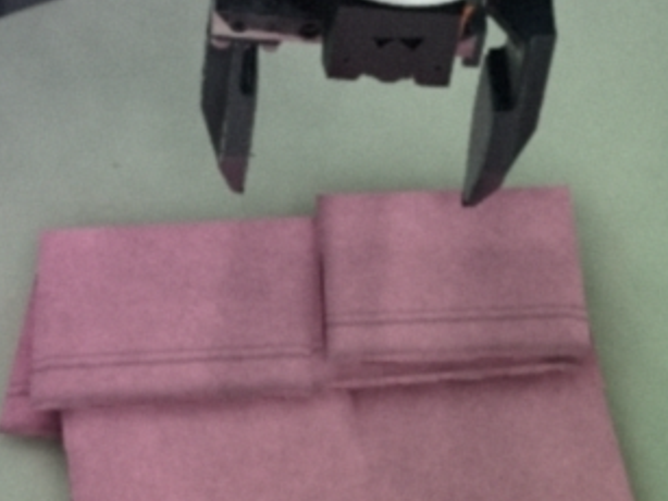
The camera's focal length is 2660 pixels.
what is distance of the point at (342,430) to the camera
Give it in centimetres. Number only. 83.5
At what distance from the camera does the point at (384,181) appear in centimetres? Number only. 91.9
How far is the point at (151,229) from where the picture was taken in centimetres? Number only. 88.7
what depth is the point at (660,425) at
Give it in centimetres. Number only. 84.8
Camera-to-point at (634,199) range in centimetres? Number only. 91.0
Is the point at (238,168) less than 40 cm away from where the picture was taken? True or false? False.
